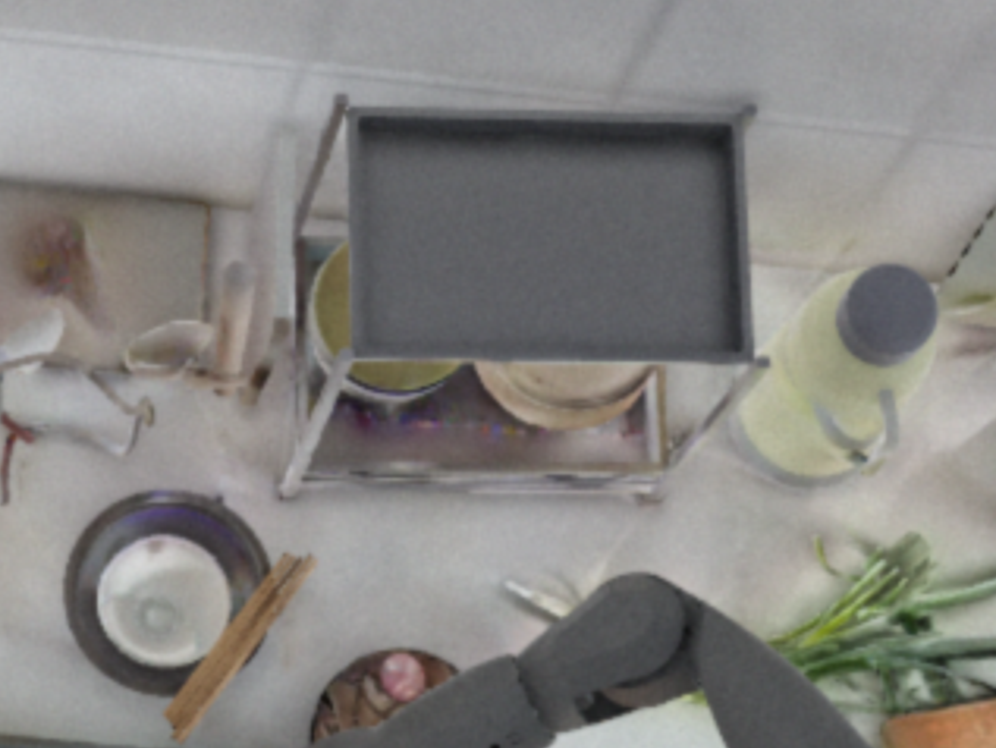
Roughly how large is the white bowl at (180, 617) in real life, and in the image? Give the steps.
True span ~ 13.1 cm
Edges: (116, 553), (210, 646)
Span in pixels = sqrt((210 - 116)**2 + (646 - 553)**2) = 132 px
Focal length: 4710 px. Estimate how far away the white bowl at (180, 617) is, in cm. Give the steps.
Distance from the camera = focal length * true span / span in pixels = 4710 * 13.1 / 132 = 467.4 cm
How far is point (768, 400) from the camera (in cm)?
478.7
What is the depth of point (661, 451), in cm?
479.1
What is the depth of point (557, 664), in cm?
445.5
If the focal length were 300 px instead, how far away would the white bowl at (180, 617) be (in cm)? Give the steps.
Distance from the camera = focal length * true span / span in pixels = 300 * 13.1 / 132 = 29.8 cm
